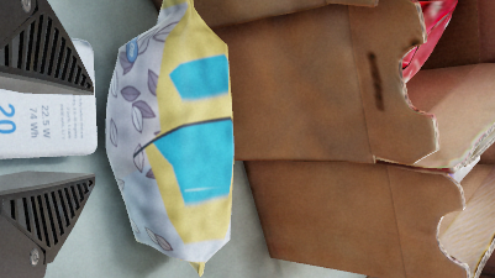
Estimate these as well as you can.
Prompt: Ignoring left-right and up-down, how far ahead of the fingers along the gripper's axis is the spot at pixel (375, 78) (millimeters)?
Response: 132

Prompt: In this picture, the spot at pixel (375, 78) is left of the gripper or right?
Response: right

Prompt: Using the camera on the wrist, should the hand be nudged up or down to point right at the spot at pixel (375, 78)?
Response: up

